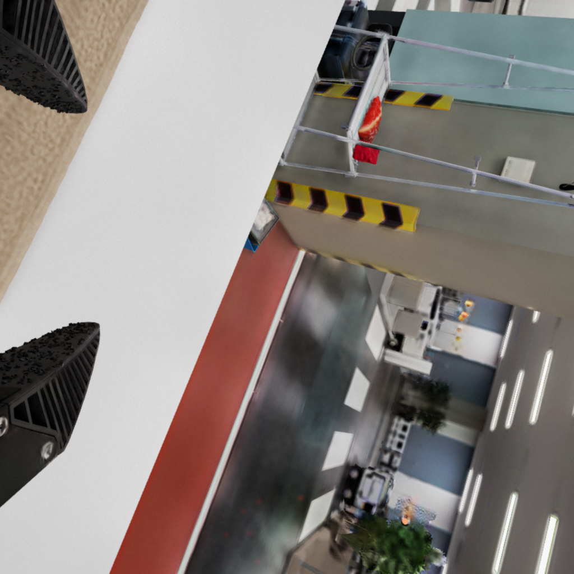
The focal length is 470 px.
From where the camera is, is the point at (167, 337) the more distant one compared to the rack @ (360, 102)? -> No.
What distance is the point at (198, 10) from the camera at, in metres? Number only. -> 0.426
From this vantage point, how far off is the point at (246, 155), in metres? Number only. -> 0.573
